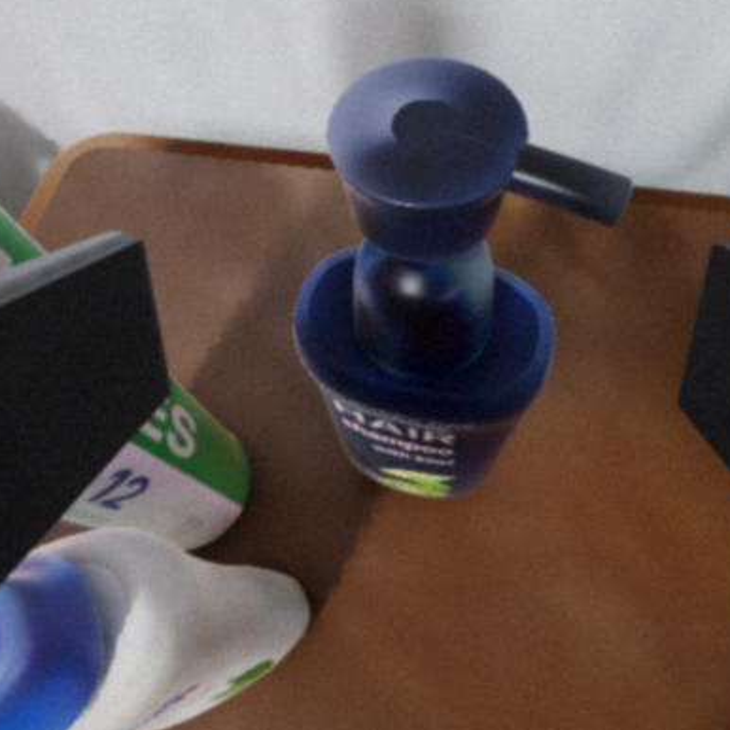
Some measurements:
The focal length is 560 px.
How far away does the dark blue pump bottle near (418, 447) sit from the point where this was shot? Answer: 0.196 meters
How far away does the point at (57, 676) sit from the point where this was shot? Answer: 0.109 meters
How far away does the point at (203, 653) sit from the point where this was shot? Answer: 0.146 meters
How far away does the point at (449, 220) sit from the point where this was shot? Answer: 0.093 meters
